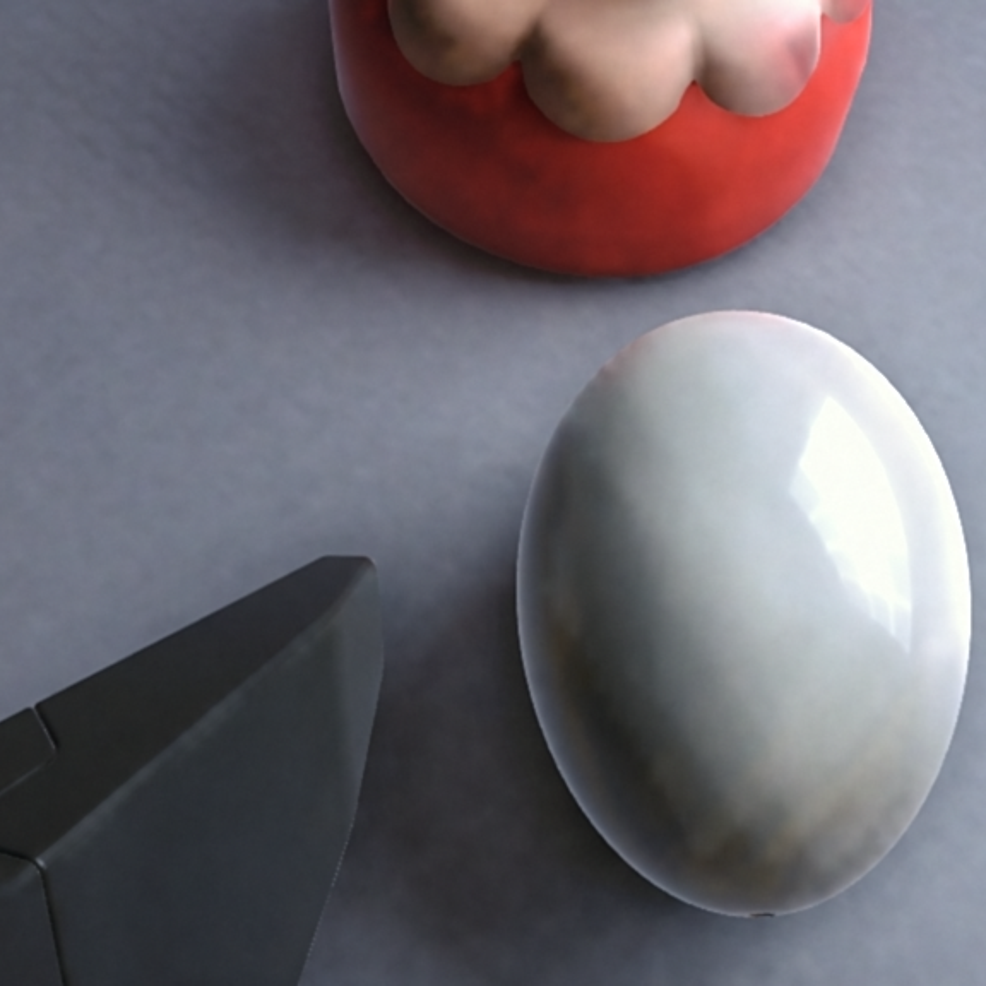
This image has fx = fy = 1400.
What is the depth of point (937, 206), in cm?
17.7
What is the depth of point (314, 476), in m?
0.151
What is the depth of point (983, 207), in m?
0.178
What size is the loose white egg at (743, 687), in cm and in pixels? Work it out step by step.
True size ≈ 5.1 cm
Opposite edges: (743, 311), (743, 915)
Apparent size = 915 - 311 = 604 px
